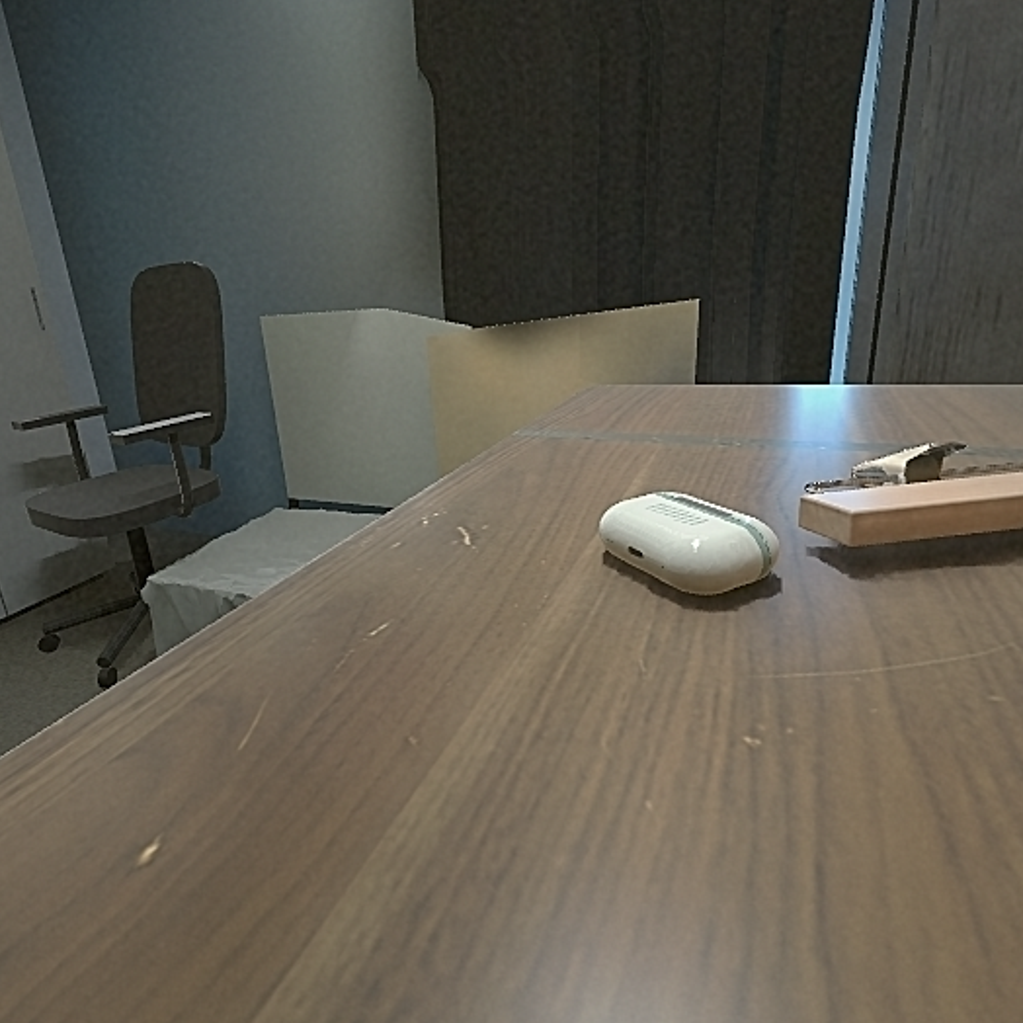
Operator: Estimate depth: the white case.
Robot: Approx. 22.3 cm.
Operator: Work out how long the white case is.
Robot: Approx. 6.0 cm.
